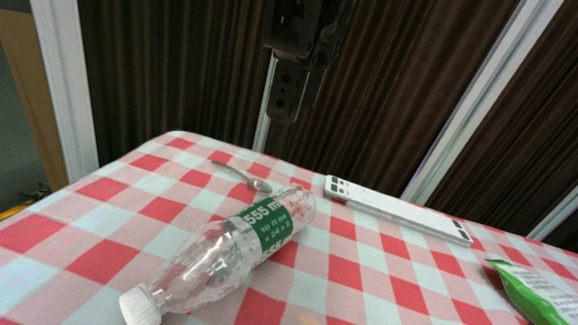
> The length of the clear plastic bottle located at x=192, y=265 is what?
18.8 centimetres
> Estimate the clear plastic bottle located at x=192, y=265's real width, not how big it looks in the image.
5.7 centimetres
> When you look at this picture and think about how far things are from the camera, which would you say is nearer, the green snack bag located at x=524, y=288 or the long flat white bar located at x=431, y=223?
the green snack bag
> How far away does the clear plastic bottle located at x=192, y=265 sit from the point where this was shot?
17.4 centimetres
